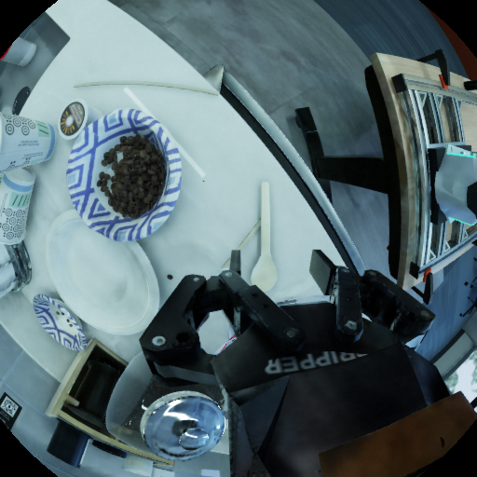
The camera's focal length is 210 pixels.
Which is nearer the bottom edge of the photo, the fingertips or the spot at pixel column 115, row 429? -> The spot at pixel column 115, row 429 is nearer the bottom of the photo than the fingertips.
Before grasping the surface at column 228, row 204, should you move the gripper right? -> No.
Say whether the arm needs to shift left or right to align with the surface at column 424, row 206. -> I'd say right.
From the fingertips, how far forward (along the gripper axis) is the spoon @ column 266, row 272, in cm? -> 9.3 cm more.
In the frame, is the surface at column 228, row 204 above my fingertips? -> Yes.
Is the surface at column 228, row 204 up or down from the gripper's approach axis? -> To aim directly at the surface at column 228, row 204, the end effector must shift, in its own frame, up.
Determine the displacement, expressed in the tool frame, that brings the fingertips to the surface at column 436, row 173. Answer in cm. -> It's 38.3 cm to the right, 10.8 cm up and 14.2 cm forward.
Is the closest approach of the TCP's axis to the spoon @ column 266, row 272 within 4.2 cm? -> No.
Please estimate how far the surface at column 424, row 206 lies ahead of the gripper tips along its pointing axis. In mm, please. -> Looks like 168 mm.
